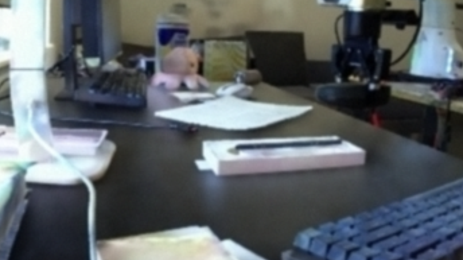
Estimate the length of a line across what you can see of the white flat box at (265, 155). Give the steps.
Real span ≈ 21.3 cm
Edges: (206, 158), (365, 152)
Apparent span = √((365 − 206)² + (158 − 152)²) = 159 px
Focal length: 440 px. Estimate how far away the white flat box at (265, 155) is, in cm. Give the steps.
Depth = focal length × real span ÷ apparent span = 440 × 21.3 ÷ 159 = 58.9 cm
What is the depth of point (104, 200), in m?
0.416
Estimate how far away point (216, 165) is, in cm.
52.0
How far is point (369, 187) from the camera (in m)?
0.498
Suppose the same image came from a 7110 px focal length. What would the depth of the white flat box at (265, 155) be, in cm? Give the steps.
Depth = focal length × real span ÷ apparent span = 7110 × 21.3 ÷ 159 = 952.5 cm
